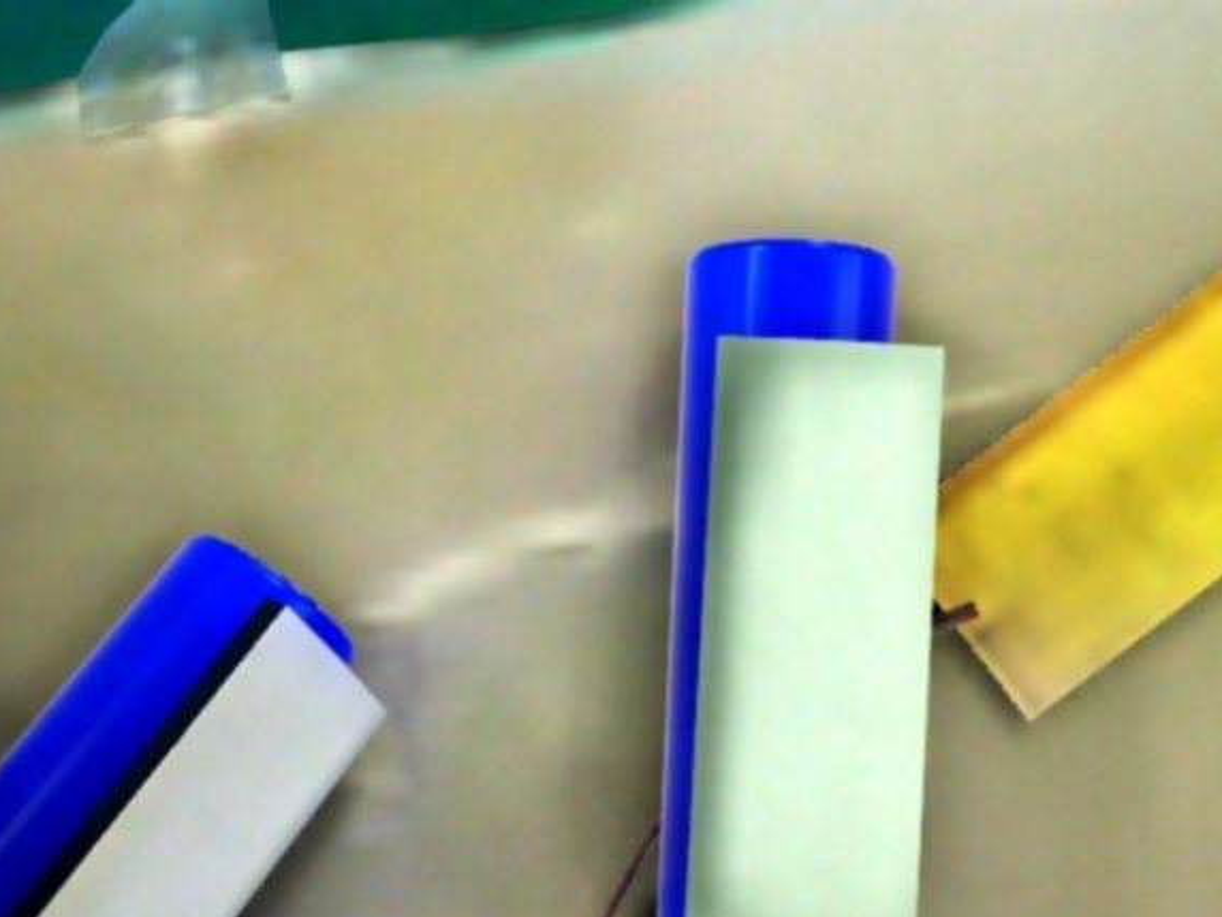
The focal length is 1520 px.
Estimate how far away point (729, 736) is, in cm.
12.3
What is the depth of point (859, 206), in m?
0.147
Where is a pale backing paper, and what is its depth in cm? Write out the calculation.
Position in the image: (842, 655)
Endpoints: (700, 634), (929, 646)
Size in pixels = sqrt((929 - 700)^2 + (646 - 634)^2) = 229 px
Actual size: about 1.8 cm
Distance = focal length * actual size / size in pixels = 1520 * 1.8 / 229 = 11.9 cm
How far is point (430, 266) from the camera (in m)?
0.148
